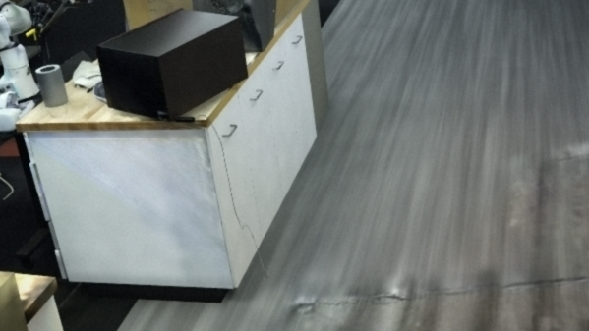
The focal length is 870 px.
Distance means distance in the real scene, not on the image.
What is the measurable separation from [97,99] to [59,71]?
19.2cm

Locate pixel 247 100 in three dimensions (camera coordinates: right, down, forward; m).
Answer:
(-0.204, -0.280, 3.726)

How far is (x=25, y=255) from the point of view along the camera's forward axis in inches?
158.96

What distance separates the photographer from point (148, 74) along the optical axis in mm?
3177

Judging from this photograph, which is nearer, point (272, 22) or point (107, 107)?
point (107, 107)

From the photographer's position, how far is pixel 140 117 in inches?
131.62

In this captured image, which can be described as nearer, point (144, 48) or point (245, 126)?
point (144, 48)

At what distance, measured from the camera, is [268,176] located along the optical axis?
13.187 ft

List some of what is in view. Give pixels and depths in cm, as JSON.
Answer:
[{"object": "silver metal cylinder", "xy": [57, 91], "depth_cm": 355.0}, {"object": "microwave", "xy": [186, 58], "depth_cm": 323.2}]

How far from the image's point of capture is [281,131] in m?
4.220

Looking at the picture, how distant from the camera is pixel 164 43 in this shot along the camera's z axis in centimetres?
323.2

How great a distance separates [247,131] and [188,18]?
0.555 meters

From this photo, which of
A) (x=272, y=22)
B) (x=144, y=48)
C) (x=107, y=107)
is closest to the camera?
(x=144, y=48)

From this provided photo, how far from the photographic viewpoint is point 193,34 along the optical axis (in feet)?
10.795

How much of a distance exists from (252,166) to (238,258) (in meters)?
0.426

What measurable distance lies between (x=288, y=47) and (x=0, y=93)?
1.400 m

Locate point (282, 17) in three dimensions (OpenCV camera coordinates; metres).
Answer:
(-0.059, -0.738, 4.295)

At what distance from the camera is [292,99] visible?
4.405 metres
